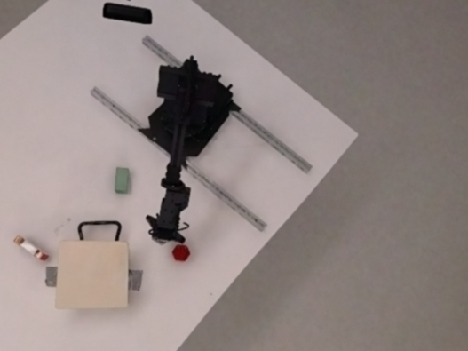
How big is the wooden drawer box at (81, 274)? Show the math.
Physical size: about 15.4 cm
Opposite edges: (56, 274), (128, 275)
Size in the image = sqrt((128 - 56)^2 + (275 - 274)^2) = 72 px
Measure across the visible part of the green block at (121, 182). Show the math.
Physical size: about 6.4 cm
Opposite edges: (120, 193), (123, 168)
Size in the image = sqrt((123 - 120)^2 + (193 - 168)^2) = 25 px
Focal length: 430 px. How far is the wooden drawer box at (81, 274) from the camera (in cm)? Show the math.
Depth = focal length * physical size / size in the image = 430 * 15.4 / 72 = 92.0 cm
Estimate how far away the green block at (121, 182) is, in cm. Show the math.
Depth = focal length * physical size / size in the image = 430 * 6.4 / 25 = 110.1 cm
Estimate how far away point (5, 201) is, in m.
1.064
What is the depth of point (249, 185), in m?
1.149
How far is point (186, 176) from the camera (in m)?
1.134
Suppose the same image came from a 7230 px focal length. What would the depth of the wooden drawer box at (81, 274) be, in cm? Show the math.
Depth = focal length * physical size / size in the image = 7230 * 15.4 / 72 = 1546.4 cm
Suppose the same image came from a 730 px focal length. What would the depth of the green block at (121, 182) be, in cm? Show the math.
Depth = focal length * physical size / size in the image = 730 * 6.4 / 25 = 186.9 cm
